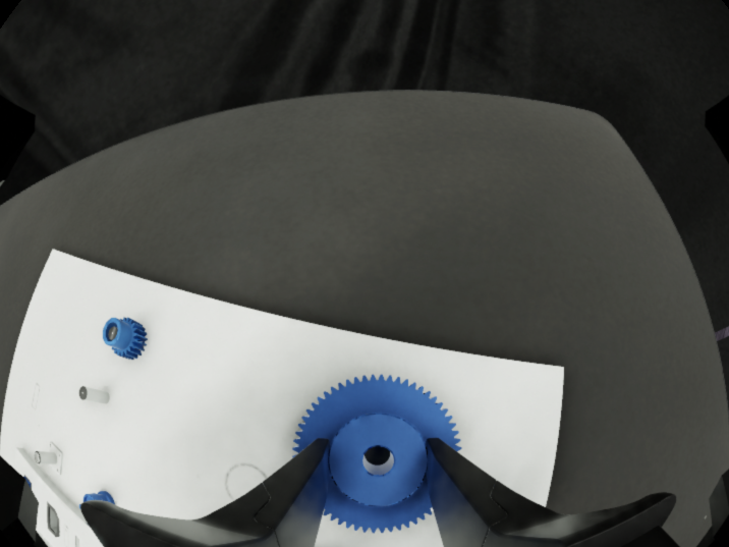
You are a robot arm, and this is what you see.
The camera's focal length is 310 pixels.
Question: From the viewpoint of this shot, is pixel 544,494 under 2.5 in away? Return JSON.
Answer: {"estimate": false}

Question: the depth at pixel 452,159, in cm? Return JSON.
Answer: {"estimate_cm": 20.0}

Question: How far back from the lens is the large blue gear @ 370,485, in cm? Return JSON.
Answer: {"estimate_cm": 8.5}

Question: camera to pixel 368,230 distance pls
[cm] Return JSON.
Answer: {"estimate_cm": 17.5}

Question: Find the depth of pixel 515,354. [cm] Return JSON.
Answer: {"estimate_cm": 14.1}

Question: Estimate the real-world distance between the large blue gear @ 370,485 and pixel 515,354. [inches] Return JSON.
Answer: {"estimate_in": 3.9}

